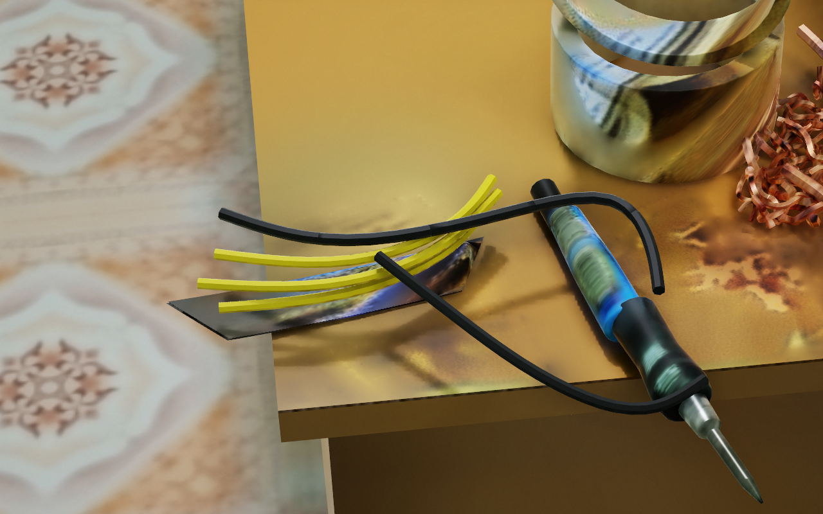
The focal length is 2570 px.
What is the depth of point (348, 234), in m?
0.990
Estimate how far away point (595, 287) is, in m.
0.992
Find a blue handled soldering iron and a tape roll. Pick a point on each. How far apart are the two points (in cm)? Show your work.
Blue handled soldering iron: pixel (656, 351), depth: about 96.1 cm
Tape roll: pixel (728, 32), depth: about 104.0 cm
Difference across the image: about 13.2 cm
Depth difference = 104.0 - 96.1 = 7.9 cm
Straight-line distance = sqrt(difference across the image^2 + depth difference^2) = sqrt(13.2^2 + 7.9^2) = 15.4 cm
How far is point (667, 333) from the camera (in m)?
0.970
